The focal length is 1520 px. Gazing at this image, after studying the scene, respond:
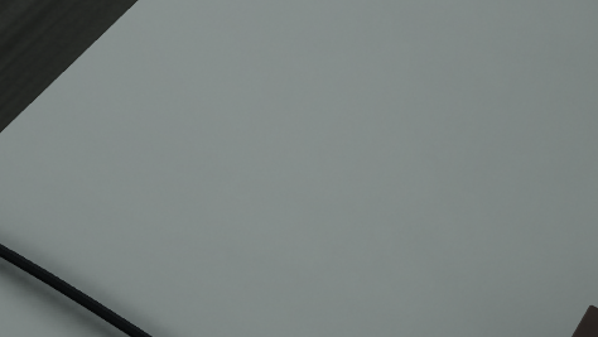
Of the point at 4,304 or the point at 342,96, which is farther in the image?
the point at 342,96

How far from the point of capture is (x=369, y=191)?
722mm

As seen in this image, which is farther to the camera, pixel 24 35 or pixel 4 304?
pixel 24 35

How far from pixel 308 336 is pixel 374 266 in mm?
51

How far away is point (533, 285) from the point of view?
70.0 centimetres

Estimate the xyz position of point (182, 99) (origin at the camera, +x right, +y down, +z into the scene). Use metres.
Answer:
(-0.057, -0.034, 0.743)

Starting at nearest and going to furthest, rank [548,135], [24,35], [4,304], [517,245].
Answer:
[4,304] < [517,245] < [548,135] < [24,35]

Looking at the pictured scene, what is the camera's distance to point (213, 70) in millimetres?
759

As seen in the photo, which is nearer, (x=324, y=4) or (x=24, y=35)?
(x=324, y=4)

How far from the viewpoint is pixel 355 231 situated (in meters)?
0.705

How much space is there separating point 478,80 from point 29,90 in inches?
37.83

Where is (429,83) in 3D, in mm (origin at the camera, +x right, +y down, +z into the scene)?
(66, -43, 774)

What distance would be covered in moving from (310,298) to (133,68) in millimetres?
156

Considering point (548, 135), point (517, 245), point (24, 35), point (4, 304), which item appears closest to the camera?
point (4, 304)

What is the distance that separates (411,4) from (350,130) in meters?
0.100

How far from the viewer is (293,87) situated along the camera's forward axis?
0.759 metres

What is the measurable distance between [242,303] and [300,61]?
15.4 cm

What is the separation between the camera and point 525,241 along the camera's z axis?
0.716m

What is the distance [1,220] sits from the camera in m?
0.681

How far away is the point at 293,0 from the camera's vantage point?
0.799 m

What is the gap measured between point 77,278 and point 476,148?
0.210 m

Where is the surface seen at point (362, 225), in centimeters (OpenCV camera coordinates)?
(3.0, 2.6, 70.8)

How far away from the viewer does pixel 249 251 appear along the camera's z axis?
27.14 inches
